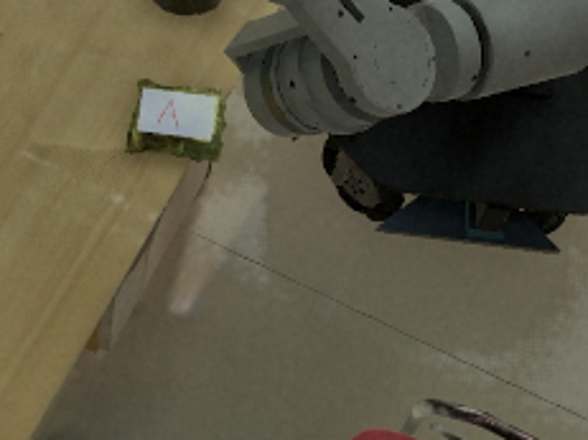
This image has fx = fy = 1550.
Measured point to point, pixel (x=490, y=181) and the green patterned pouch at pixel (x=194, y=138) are 0.69m apart.
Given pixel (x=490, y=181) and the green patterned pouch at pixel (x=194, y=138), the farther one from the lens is pixel (x=490, y=181).
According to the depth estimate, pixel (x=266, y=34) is 1.22m from the camera.
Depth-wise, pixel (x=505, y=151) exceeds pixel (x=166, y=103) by 0.60m.
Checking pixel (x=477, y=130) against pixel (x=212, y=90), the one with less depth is pixel (x=212, y=90).
